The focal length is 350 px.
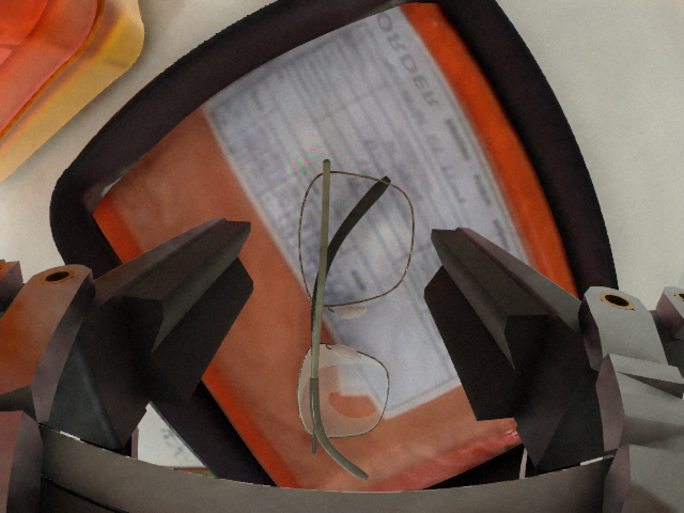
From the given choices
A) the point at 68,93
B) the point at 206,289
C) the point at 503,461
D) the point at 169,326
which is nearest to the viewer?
the point at 169,326

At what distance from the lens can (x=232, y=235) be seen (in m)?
0.084

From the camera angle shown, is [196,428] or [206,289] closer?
[206,289]

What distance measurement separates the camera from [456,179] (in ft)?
0.438

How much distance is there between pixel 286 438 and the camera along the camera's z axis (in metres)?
0.157

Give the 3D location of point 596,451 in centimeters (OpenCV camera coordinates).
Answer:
(4.3, 3.3, 4.2)

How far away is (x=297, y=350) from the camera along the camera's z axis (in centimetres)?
15.0

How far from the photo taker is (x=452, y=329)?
0.254 feet

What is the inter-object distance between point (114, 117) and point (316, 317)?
0.095 meters

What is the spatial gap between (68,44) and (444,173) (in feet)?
0.496

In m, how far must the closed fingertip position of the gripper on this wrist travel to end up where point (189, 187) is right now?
0.076

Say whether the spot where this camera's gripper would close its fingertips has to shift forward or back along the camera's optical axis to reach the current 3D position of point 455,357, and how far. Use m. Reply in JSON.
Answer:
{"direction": "back", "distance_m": 0.035}

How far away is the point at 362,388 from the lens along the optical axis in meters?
0.151

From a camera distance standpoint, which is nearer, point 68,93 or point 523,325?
point 523,325

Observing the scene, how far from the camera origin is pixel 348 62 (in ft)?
0.403

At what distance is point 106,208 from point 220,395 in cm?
9.8

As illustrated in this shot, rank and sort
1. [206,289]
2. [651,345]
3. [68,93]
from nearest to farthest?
1. [651,345]
2. [206,289]
3. [68,93]

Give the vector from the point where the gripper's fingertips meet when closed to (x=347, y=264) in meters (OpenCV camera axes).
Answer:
(0.003, 0.003, 0.038)

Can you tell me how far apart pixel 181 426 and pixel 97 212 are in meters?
0.097

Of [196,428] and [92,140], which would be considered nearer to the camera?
[92,140]

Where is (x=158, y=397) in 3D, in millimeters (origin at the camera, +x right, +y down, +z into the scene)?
(-33, 25, 54)

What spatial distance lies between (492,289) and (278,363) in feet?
0.384

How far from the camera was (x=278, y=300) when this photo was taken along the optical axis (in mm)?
146

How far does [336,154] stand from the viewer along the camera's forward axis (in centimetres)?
13.4

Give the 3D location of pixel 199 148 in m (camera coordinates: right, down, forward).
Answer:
(-0.058, -0.044, 0.132)

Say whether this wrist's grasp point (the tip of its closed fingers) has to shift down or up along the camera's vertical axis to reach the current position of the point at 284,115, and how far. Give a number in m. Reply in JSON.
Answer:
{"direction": "up", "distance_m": 0.055}
